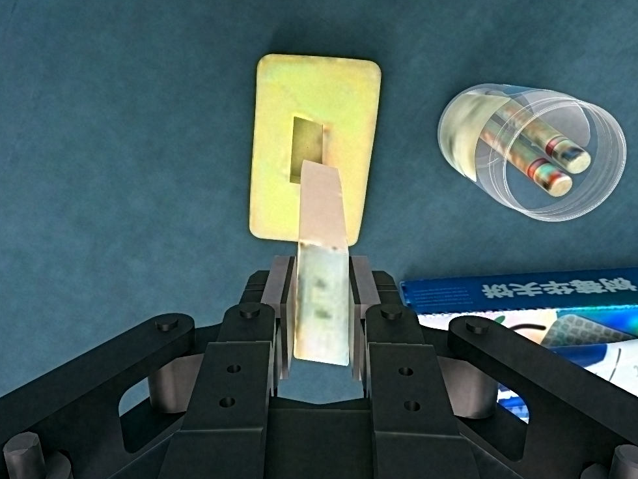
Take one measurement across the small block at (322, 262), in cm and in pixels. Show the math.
True size ≈ 1.5 cm
Endpoints: (297, 262), (348, 262)
Size in pixels = 348 − 297 = 51 px
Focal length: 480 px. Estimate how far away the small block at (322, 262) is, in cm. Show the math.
Depth = focal length × true size ÷ size in pixels = 480 × 1.5 ÷ 51 = 14.1 cm
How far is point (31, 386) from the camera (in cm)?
8.8
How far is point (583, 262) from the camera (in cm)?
34.0
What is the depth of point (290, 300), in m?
0.132
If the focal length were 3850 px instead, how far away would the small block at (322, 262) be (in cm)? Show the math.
Depth = focal length × true size ÷ size in pixels = 3850 × 1.5 ÷ 51 = 113.2 cm
